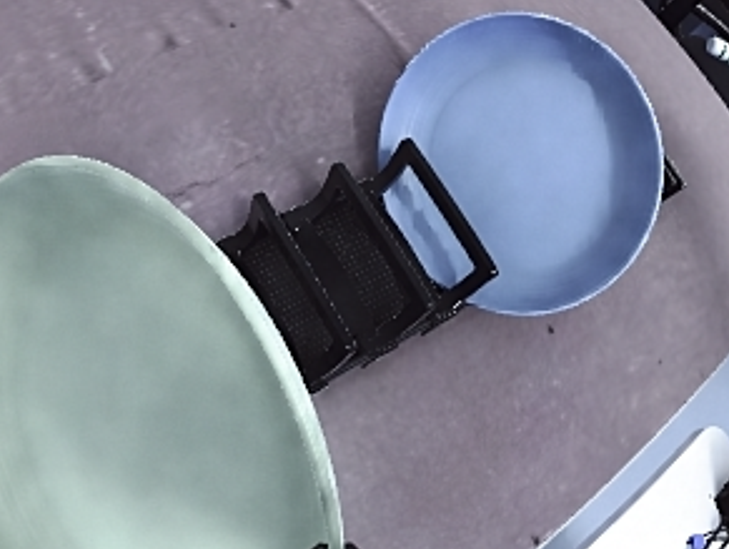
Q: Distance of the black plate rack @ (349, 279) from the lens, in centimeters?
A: About 36.8 centimeters
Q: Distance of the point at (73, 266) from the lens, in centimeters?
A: About 17.1 centimeters
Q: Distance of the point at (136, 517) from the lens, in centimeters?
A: About 17.1 centimeters
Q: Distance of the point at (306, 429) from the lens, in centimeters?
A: About 10.4 centimeters
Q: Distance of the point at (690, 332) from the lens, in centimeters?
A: About 47.6 centimeters
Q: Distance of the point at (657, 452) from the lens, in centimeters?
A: About 131.6 centimeters
